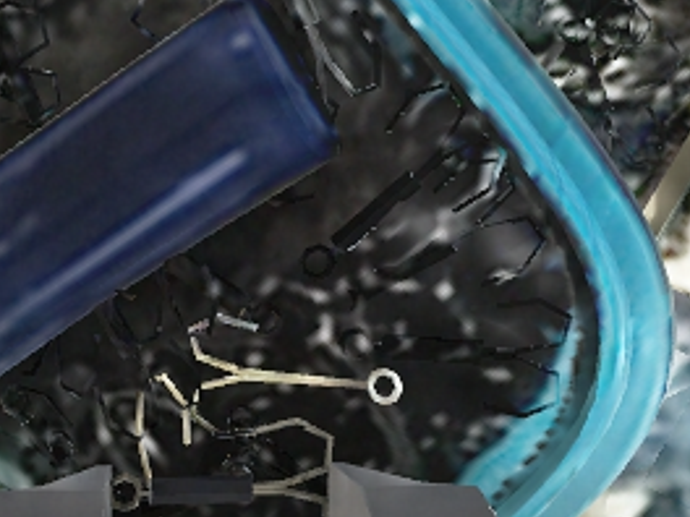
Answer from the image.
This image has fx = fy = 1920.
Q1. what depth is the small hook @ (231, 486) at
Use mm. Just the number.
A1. 224

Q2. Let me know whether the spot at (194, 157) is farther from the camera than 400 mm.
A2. Nope.

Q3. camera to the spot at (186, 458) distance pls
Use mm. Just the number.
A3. 245

